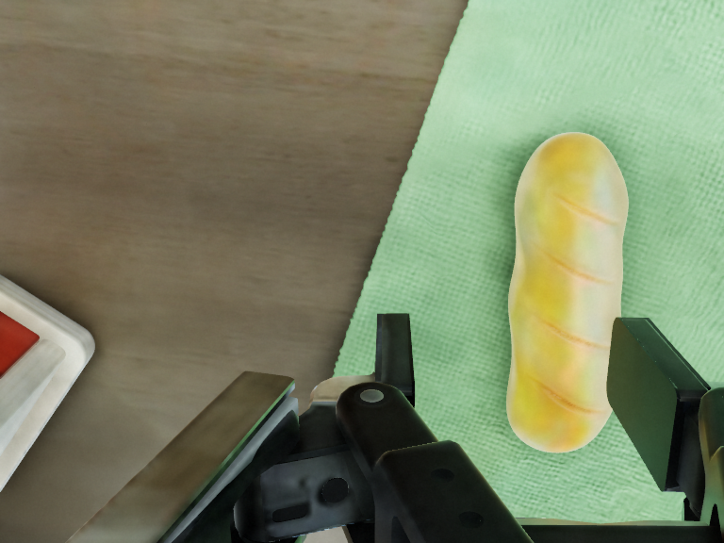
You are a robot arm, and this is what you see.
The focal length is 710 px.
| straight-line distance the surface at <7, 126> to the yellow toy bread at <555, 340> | 17.4 cm |
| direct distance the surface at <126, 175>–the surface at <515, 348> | 13.0 cm |
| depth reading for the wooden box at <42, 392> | 23.6 cm |
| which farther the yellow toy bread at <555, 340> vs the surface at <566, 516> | The surface at <566, 516> |
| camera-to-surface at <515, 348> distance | 21.5 cm |
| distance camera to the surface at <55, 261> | 22.9 cm |
